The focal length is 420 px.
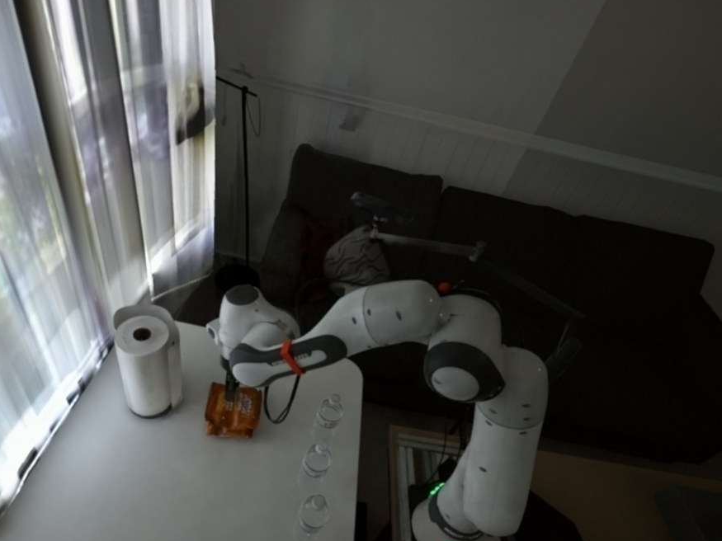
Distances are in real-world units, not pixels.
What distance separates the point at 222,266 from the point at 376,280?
112.1 centimetres

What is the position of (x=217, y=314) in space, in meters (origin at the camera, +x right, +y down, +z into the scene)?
(-0.856, 0.279, 2.386)

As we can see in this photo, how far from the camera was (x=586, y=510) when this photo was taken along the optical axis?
4.193 ft

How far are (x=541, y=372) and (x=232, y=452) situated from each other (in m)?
0.81

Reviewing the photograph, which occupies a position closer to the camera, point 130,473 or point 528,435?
point 528,435

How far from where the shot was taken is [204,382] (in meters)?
1.21

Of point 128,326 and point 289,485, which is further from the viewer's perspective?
point 289,485

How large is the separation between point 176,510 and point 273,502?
23.2cm

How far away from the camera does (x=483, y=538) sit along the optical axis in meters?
0.98

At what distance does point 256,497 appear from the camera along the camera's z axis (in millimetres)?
1009

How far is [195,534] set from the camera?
91.0cm

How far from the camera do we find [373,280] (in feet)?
7.20

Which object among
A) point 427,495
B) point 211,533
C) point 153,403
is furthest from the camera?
point 427,495

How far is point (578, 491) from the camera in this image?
4.326 ft

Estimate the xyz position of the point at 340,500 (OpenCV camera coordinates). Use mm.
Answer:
(-59, 603, 1064)

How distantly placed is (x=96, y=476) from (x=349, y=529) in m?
0.64

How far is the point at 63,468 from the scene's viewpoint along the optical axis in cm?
93.2
